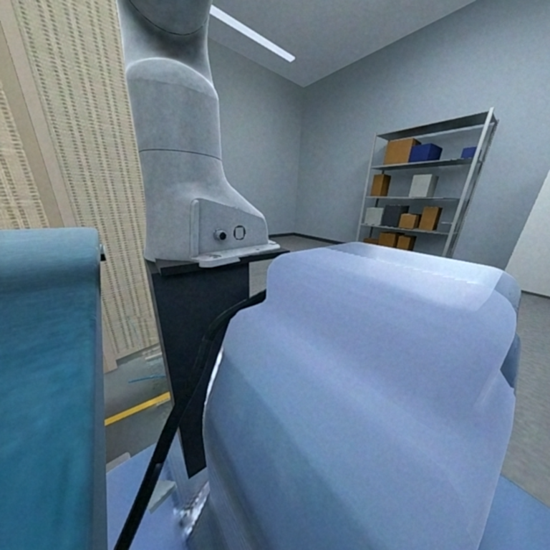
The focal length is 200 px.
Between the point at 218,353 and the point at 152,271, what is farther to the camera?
the point at 218,353

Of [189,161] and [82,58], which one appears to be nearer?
[189,161]

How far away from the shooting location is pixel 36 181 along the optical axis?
71.0 centimetres

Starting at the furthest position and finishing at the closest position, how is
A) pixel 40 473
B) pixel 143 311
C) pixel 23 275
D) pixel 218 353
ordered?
pixel 143 311, pixel 218 353, pixel 23 275, pixel 40 473

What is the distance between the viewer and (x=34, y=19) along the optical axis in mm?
626

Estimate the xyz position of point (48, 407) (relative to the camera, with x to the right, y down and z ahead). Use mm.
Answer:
(-103, 60, 93)

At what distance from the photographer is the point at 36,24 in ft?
2.065

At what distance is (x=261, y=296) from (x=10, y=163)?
997 mm

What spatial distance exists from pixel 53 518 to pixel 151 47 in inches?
16.38

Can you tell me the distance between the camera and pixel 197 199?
265 millimetres

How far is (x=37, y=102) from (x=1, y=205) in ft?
1.176

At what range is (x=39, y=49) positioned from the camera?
64.6 centimetres

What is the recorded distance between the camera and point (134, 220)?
37.01 inches

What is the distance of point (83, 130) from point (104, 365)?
1.021 metres

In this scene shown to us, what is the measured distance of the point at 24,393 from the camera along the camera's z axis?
0.099 meters

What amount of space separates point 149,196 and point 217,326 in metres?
0.197

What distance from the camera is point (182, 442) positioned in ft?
1.213

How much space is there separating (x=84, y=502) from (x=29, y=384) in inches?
2.95

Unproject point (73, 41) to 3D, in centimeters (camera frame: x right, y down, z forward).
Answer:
(-67.7, -78.5, 68.7)

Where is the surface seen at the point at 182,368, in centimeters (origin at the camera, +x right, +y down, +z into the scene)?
(-14.7, 14.8, 32.4)

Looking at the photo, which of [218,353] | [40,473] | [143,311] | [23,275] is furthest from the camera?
[143,311]

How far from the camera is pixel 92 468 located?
0.247 feet

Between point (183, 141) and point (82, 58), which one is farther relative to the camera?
point (82, 58)
